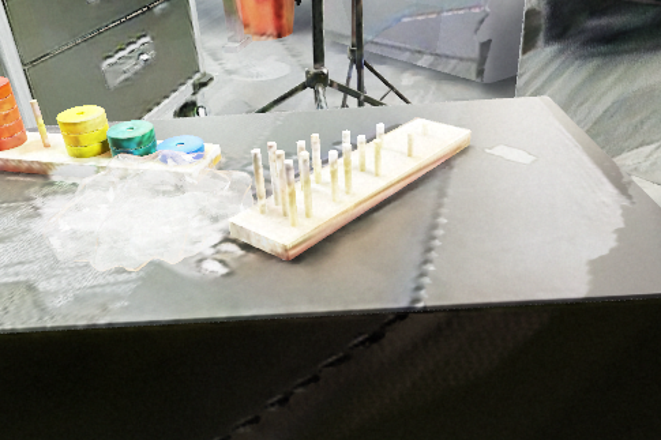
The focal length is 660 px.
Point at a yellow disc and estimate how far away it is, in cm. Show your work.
Position in the image: (85, 124)
Endpoints: (57, 119), (107, 119)
Span in pixels = 107 − 57 = 50 px
Real span ≈ 3.7 cm
Depth = focal length × real span ÷ span in pixels = 660 × 3.7 ÷ 50 = 48.8 cm
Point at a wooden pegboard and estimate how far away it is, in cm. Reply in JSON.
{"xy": [285, 236], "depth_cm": 40.4}
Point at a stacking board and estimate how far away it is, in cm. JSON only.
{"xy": [41, 161], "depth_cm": 51.8}
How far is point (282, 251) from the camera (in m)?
0.400
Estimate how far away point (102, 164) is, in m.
0.507
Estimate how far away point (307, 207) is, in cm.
41.7
